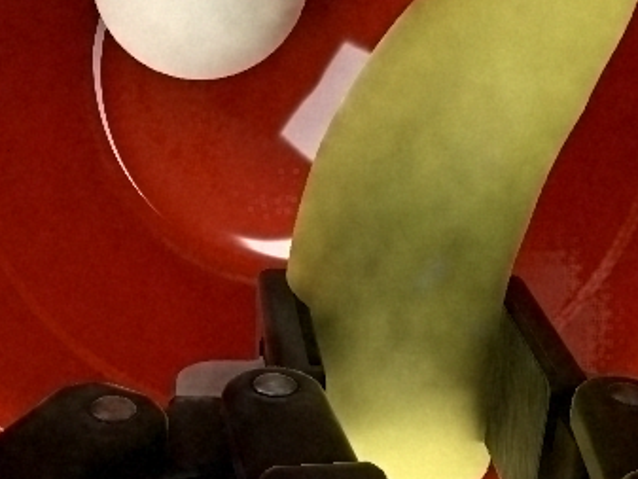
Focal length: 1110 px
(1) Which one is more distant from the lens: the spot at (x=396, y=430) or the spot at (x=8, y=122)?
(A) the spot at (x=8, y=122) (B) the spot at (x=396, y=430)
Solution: A
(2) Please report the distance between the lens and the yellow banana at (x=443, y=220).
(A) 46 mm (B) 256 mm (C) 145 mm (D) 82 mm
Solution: C
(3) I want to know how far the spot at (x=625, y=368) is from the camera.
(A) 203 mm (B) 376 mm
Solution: A
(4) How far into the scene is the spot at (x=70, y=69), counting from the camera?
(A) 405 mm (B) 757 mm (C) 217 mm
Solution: C
